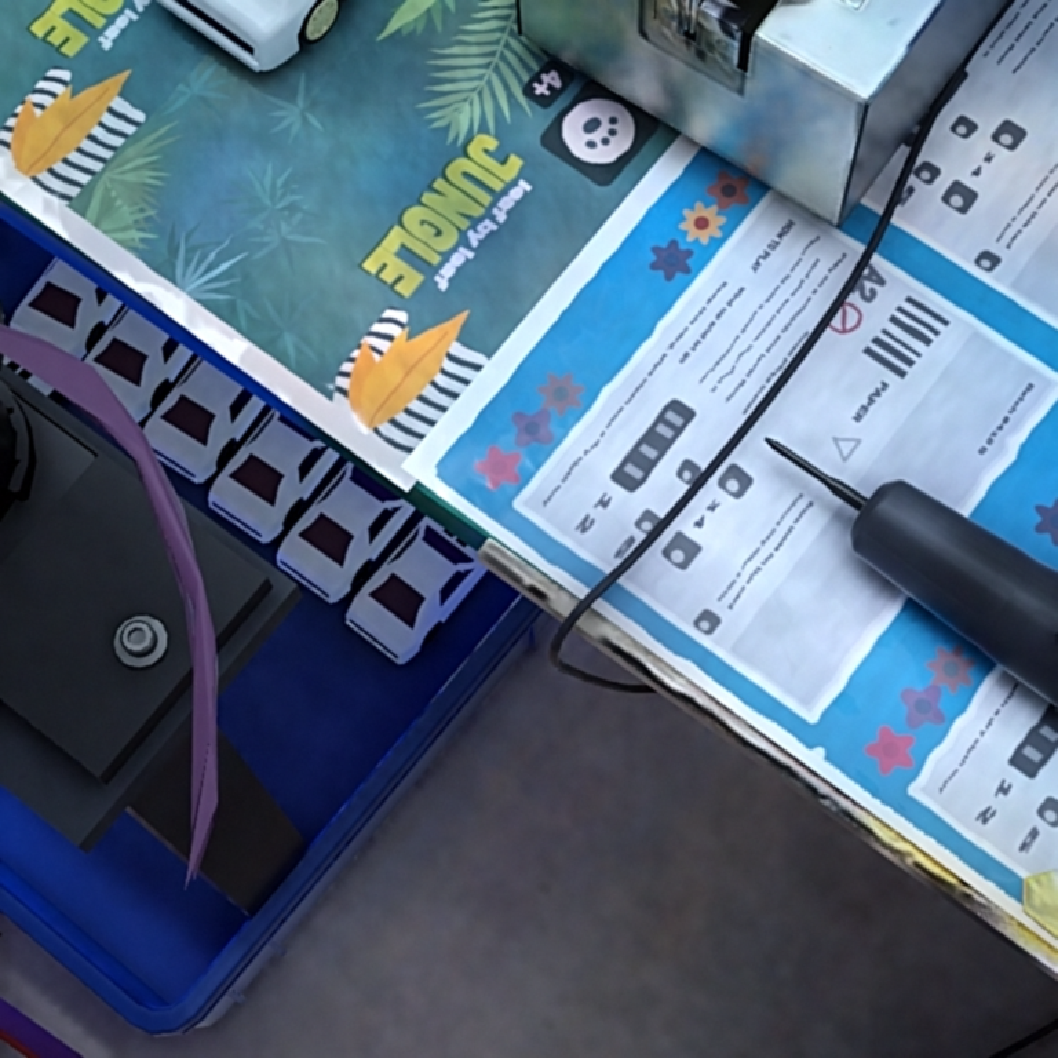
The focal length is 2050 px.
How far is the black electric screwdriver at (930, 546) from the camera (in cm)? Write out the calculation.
True size ≈ 2.7 cm
Edges: (899, 587), (957, 512)
Size in pixels = √((957 - 899)² + (587 - 512)²) = 95 px
Distance = focal length · true size / size in pixels = 2050 · 2.7 / 95 = 58.3 cm
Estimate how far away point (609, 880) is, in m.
1.300
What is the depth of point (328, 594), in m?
1.339
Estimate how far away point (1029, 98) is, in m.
0.650
